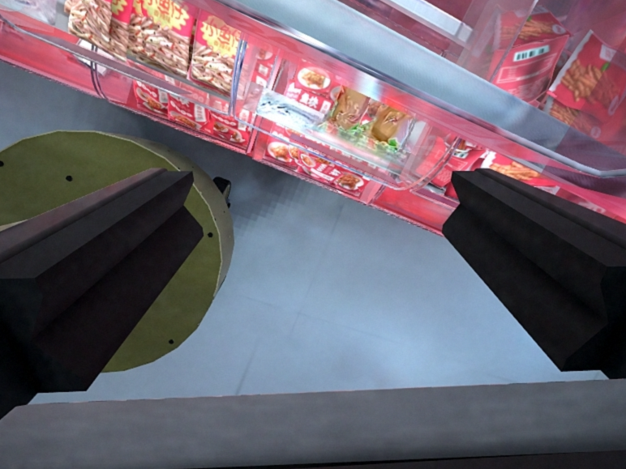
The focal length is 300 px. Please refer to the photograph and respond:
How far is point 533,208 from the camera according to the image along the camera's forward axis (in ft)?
0.196

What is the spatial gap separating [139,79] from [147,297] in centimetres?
37.2

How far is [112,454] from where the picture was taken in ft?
0.073

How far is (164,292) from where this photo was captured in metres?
0.768

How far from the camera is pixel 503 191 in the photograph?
0.229 ft

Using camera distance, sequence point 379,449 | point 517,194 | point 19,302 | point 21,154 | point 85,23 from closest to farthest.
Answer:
point 379,449 < point 19,302 < point 517,194 < point 85,23 < point 21,154

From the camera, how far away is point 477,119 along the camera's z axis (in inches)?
4.93

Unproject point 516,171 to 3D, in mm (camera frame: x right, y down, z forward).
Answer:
(310, -99, 417)

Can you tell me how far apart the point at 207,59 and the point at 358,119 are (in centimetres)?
21.6

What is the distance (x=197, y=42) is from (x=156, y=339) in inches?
27.69

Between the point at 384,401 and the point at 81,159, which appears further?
the point at 81,159

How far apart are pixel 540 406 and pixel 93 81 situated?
0.629 meters

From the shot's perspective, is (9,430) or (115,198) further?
(115,198)

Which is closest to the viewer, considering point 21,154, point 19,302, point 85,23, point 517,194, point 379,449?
point 379,449

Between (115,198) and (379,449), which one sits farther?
(115,198)

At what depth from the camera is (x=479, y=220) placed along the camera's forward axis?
3.19 inches

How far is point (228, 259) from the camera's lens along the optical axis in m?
0.857

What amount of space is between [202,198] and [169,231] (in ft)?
2.207

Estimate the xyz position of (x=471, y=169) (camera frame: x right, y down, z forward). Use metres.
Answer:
(0.247, -0.104, 0.432)

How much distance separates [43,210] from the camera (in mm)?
700

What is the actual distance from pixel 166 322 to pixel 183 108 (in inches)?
20.87

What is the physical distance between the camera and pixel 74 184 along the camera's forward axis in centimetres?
68.9

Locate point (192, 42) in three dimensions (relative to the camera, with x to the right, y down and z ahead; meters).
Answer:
(-0.160, -0.264, 0.394)
